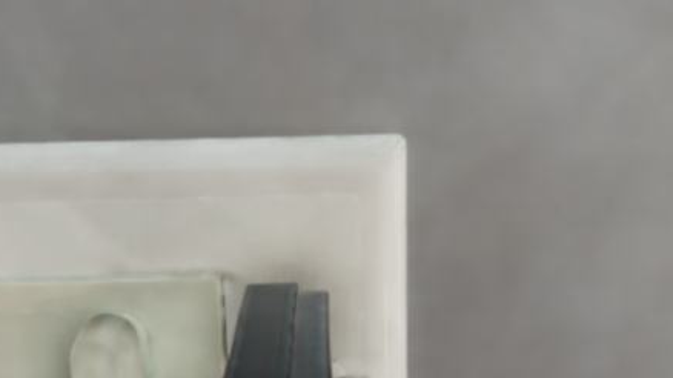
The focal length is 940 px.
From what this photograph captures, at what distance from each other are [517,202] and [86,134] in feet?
0.21

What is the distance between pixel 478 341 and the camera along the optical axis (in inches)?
5.82

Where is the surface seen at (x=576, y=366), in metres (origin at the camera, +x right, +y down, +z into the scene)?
(0.038, 0.028, 0.149)

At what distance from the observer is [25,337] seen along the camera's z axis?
14.1 centimetres

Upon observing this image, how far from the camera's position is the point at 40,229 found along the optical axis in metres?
0.14

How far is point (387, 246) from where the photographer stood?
0.451ft

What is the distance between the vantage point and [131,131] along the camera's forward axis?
0.450 feet

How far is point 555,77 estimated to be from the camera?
0.14 meters

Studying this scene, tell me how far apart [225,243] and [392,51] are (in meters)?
0.04

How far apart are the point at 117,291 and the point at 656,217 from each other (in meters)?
0.08

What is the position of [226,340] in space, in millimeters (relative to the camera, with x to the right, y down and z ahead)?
(-16, 23, 140)

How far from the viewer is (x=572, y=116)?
138 mm

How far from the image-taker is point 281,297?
0.12 metres

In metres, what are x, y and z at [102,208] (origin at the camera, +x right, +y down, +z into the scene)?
(-0.034, 0.003, 0.134)

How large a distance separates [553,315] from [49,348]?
0.08 metres

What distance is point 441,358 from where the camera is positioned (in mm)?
148

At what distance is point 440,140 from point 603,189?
26 mm

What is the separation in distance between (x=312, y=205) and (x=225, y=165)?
0.045 feet
